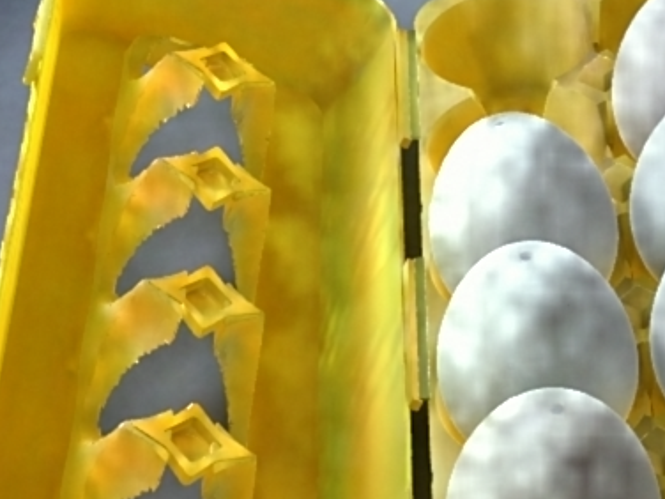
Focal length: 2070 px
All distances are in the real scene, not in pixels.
The distance from the spot at (158, 112) to the spot at (545, 234) is 4.7 inches.
Given the spot at (181, 25) and the spot at (545, 234), the farther one from the lens is the spot at (181, 25).
When the spot at (57, 264) and the spot at (16, 46) are compared by camera distance, the farther is the spot at (16, 46).
In this image, the depth of the spot at (246, 161) is roughly 20.6 inches.
Measured from the camera, the spot at (489, 69) is 22.1 inches away.
The distance from the camera to the spot at (158, 112) comes out to 20.4 inches.
